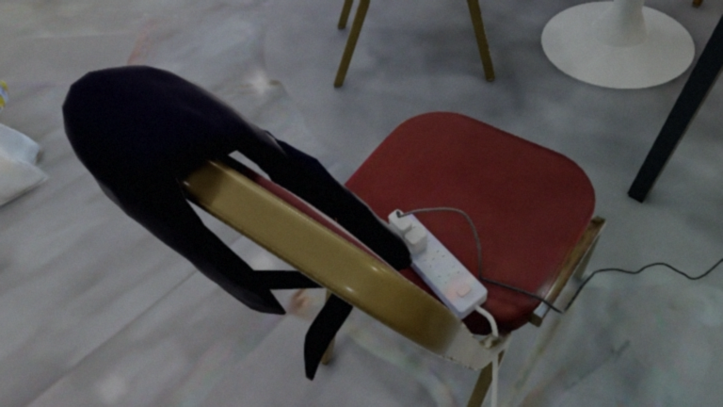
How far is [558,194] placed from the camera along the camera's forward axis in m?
0.850

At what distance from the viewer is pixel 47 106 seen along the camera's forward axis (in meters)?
1.859

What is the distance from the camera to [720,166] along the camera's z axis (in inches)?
52.99

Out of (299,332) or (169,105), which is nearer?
(169,105)

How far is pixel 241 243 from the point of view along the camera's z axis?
1382 millimetres

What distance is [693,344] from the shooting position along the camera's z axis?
3.543ft

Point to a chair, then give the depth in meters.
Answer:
(350, 45), 1.587 meters

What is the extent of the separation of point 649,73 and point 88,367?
1.809 meters

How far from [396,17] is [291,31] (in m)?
0.420

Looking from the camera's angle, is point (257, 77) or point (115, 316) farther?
point (257, 77)

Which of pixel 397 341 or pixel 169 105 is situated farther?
pixel 397 341

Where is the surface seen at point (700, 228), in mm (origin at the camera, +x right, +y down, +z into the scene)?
(853, 63, 1243)

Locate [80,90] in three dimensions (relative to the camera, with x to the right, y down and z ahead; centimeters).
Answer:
(-16.7, -6.7, 29.4)

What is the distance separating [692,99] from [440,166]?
57.1 centimetres

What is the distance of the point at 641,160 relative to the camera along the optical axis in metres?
1.388

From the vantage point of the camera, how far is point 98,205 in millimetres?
1530

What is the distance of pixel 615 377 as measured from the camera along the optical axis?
1.059 metres

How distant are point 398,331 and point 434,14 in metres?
1.822
